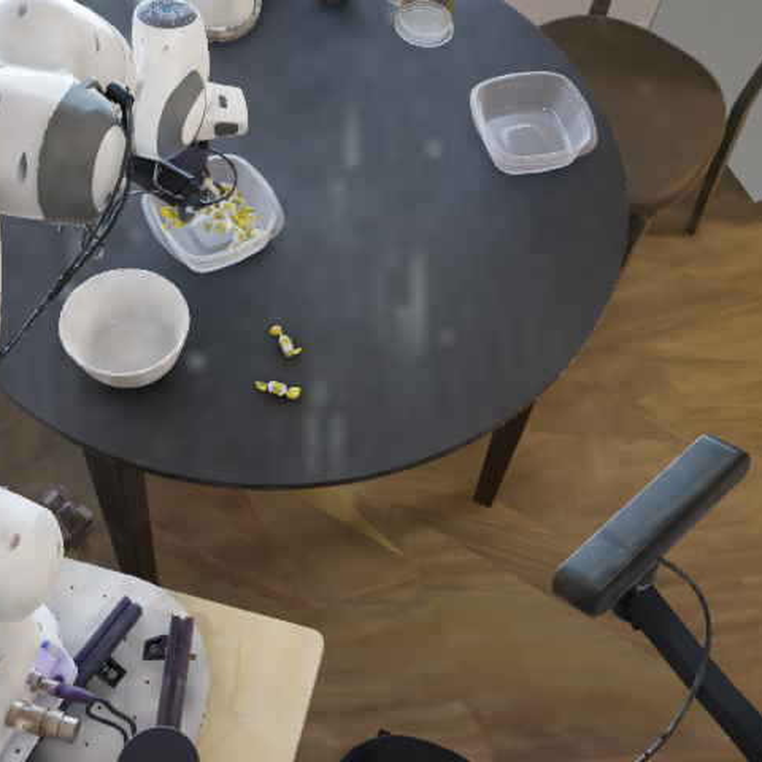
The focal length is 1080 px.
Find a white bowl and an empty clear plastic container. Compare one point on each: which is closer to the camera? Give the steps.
White bowl: pixel (129, 348), depth ≈ 140.9 cm
Empty clear plastic container: pixel (527, 138), depth ≈ 165.6 cm
Depths: 140.9 < 165.6
Answer: white bowl
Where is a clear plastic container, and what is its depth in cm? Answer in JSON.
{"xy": [192, 242], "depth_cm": 151.3}
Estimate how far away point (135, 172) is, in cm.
131.4
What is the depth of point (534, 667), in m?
1.998
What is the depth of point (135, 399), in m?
1.381
